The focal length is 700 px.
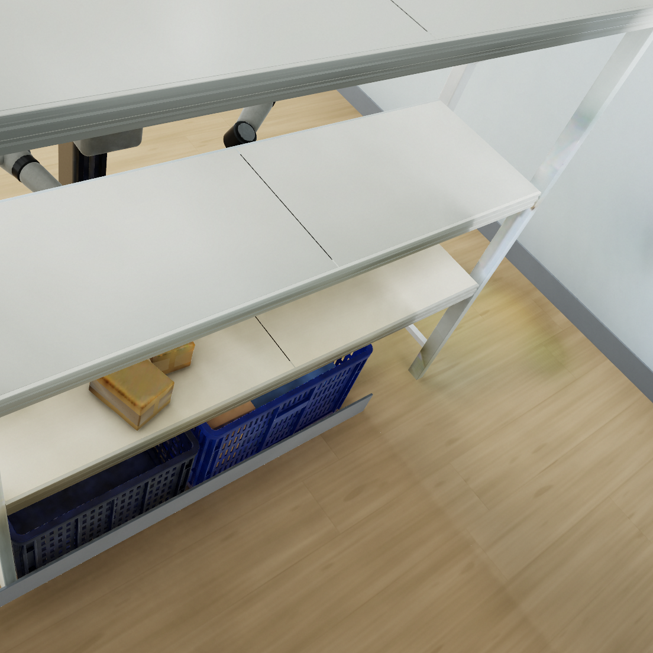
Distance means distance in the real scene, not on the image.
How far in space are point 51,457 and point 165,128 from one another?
1.889m

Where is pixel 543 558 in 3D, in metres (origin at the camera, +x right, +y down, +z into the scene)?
(0.662, 0.708, 2.147)

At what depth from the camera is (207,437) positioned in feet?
5.654

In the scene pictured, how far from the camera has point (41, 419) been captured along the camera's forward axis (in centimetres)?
142.6

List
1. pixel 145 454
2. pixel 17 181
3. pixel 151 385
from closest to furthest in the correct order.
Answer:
pixel 151 385 < pixel 145 454 < pixel 17 181

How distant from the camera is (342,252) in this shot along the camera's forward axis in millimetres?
1464

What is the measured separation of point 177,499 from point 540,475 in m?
1.218

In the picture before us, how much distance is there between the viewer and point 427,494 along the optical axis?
217.2 centimetres

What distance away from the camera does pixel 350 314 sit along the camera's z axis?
6.101 feet

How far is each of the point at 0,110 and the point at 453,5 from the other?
76.8 cm

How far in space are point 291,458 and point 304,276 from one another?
881 mm

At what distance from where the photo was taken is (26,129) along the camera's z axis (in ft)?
2.374

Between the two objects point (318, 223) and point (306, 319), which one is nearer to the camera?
point (318, 223)

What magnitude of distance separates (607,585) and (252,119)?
1.720 metres

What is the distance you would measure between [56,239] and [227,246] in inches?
12.48

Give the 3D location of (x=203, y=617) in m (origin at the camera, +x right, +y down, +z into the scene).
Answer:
(-0.311, 0.737, 1.752)

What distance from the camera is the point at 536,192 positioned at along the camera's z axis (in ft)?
5.952

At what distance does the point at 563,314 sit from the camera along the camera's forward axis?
2.894 meters

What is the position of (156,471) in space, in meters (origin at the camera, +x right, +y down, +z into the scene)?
(-0.405, 0.344, 1.652)

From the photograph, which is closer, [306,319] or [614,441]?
[306,319]

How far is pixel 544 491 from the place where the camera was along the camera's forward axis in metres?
2.306

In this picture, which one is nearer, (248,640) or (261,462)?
(248,640)

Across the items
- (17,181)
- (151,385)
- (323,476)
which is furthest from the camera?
(17,181)
